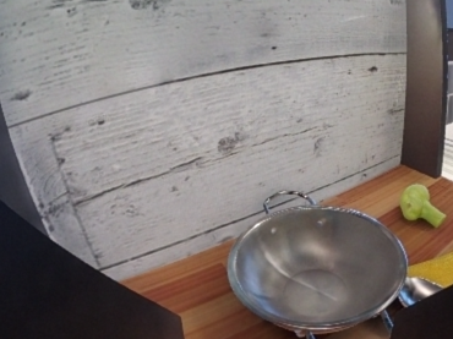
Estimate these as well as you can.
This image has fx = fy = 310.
**Would you say the green toy broccoli is less than 99 millimetres from the gripper's fingertips?**
No

**For alignment with the silver metal wok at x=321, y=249, is a left correction of the hand required?**
No

**Sideways distance, fingertips to the spot at x=369, y=328?**
About 48 millimetres right, I think.

**What depth does the camera see the silver metal wok at?**
Roughly 197 millimetres from the viewpoint.

